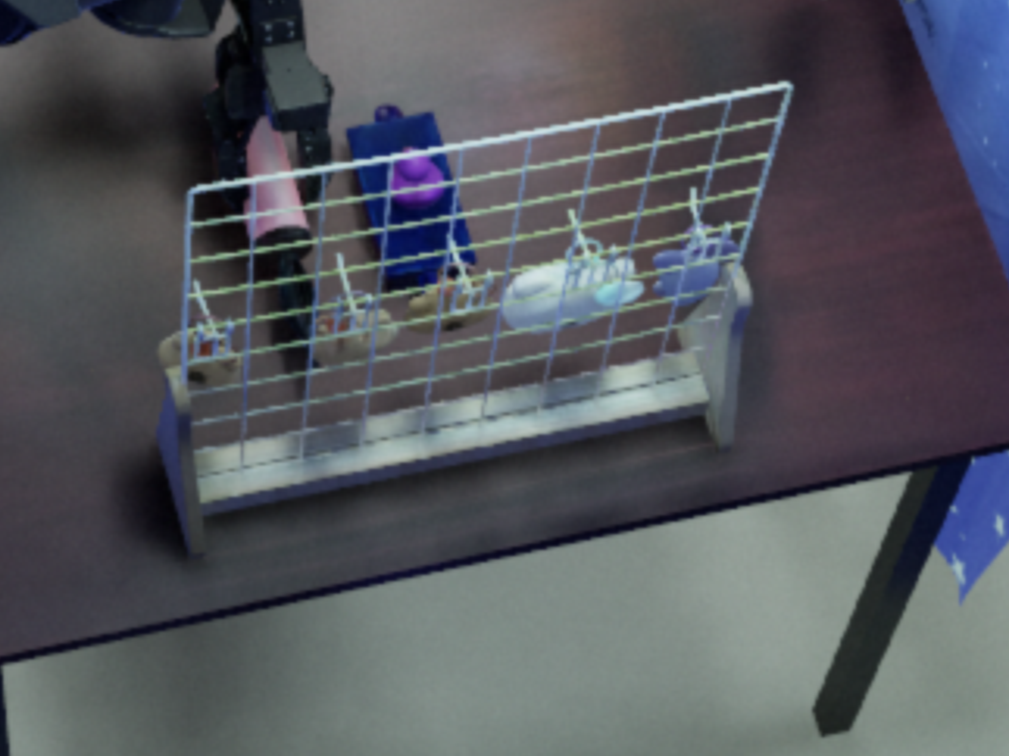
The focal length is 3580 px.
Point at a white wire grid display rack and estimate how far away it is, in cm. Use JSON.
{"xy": [545, 413], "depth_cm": 295.4}
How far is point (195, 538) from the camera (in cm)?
286.5
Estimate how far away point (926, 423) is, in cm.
302.4
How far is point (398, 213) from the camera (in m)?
3.016
